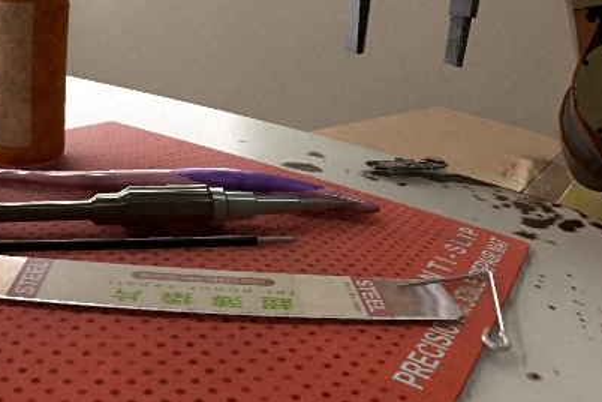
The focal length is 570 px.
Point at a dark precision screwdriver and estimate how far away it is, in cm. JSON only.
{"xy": [104, 209], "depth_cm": 14.4}
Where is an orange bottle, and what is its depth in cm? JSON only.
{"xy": [20, 30], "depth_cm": 17.2}
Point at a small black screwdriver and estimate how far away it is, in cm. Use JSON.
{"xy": [205, 240], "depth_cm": 14.8}
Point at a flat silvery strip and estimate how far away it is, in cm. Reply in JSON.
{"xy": [129, 288], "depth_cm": 12.1}
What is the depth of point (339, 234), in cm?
16.8
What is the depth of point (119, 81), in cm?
156.3
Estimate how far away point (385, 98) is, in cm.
109.1
